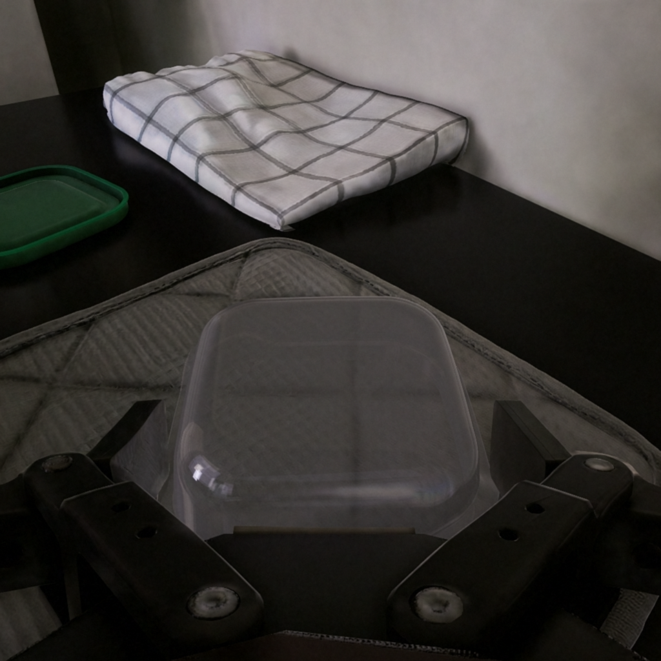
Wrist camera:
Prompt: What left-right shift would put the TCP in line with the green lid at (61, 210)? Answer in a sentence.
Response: Taken left-right from the claw, the green lid is located 5.5 in to the left.

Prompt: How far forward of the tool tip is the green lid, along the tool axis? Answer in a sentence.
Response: Measured along the approach axis, the fingertips are short of the green lid by 6.2 in.

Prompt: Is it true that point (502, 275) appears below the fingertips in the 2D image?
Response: No.

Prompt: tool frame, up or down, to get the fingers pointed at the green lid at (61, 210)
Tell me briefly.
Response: Shift up.

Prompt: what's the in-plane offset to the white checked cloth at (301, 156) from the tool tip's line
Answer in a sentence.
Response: You point straight at the white checked cloth after moving 0.7 in to the left and 3.2 in up.

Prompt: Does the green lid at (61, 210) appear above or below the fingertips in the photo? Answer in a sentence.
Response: The green lid at (61, 210) appears above the fingertips in the photo.

